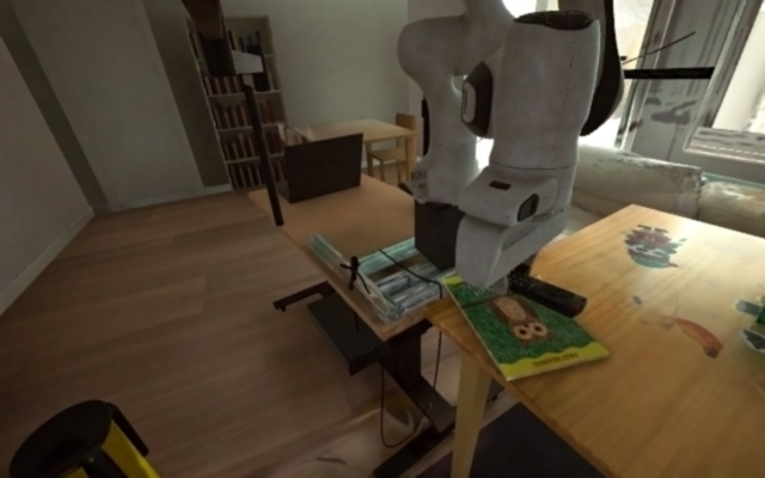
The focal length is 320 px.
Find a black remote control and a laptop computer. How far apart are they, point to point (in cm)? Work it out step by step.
Black remote control: at (569, 308), depth: about 36.0 cm
Laptop computer: at (304, 167), depth: about 135.1 cm
Difference in the image plane: about 65.8 cm
Depth difference = 135.1 - 36.0 = 99.1 cm
Distance = sqrt(difference in the image plane^2 + depth difference^2) = sqrt(65.8^2 + 99.1^2) = 119.0 cm
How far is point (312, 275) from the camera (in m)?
2.27
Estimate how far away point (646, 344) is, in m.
0.38
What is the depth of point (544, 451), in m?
0.73
